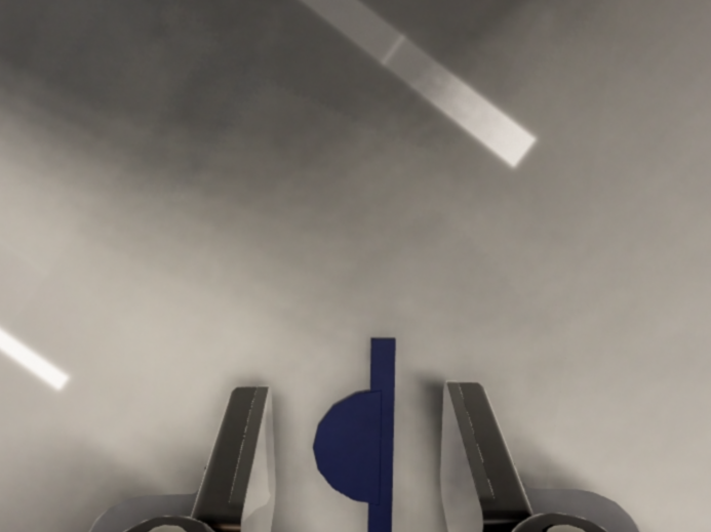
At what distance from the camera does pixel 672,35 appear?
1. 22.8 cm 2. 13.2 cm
2. 13.2 cm
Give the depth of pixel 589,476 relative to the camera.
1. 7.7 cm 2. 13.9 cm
2. 13.9 cm
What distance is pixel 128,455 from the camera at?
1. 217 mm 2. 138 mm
2. 138 mm
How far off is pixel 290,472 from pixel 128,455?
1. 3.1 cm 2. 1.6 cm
1. 3.1 cm
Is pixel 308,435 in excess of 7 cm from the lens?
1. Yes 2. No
1. Yes
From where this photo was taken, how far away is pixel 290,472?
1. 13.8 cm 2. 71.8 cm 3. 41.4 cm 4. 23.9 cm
1. 13.8 cm
